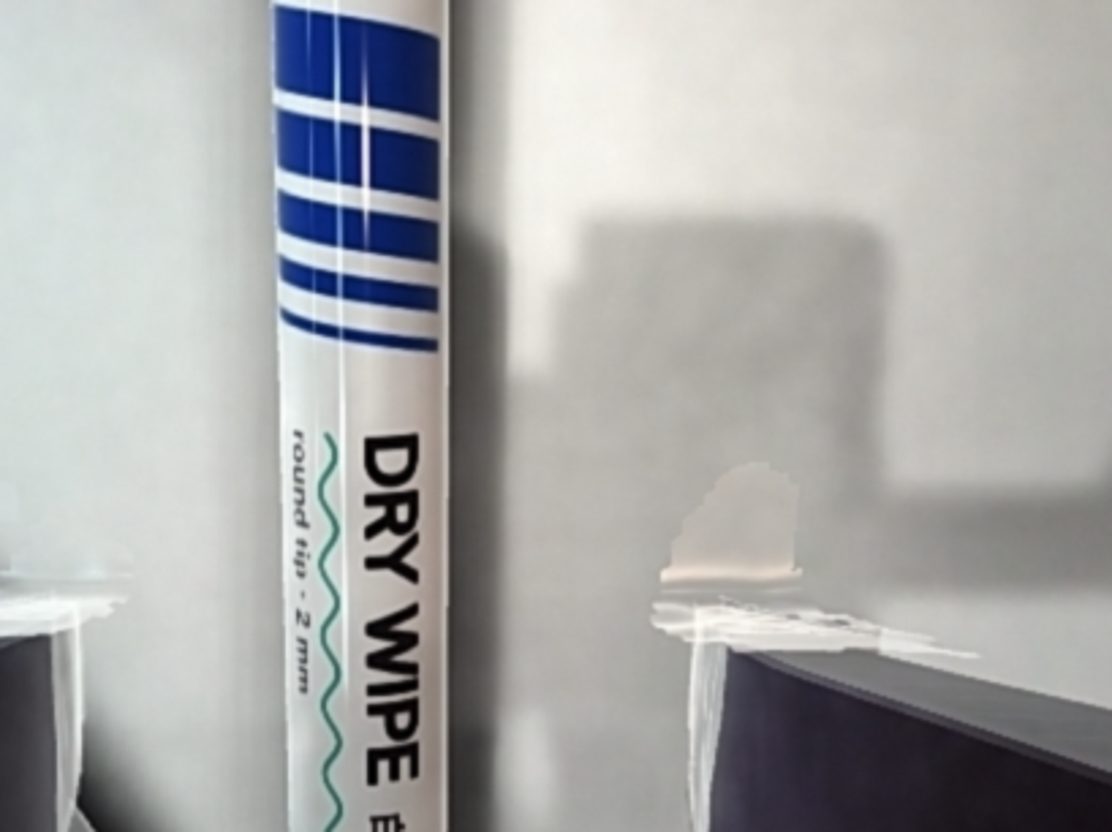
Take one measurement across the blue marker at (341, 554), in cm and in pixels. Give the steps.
True span ≈ 1.4 cm
Edges: (282, 554), (445, 554)
Span in pixels = 445 - 282 = 163 px
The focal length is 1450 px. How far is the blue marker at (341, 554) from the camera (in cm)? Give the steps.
Depth = focal length * true span / span in pixels = 1450 * 1.4 / 163 = 12.5 cm
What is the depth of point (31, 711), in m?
0.088
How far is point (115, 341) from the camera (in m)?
0.135
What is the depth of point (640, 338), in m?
0.135
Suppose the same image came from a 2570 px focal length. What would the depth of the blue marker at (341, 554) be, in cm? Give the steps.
Depth = focal length * true span / span in pixels = 2570 * 1.4 / 163 = 22.1 cm
